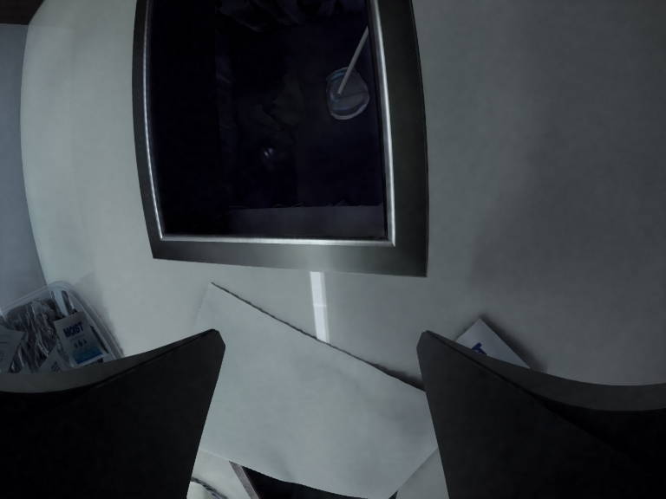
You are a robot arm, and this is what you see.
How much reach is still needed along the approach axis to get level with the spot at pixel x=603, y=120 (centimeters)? Approx. 4.3 cm
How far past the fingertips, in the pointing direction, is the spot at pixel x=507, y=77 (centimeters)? Approx. 6.1 cm
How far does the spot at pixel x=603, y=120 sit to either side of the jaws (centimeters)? Right: 12.6 cm
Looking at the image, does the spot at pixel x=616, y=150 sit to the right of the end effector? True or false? True
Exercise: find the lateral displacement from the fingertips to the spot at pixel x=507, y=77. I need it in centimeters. Right: 7.9 cm
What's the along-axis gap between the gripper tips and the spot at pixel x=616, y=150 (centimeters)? Approx. 3.6 cm
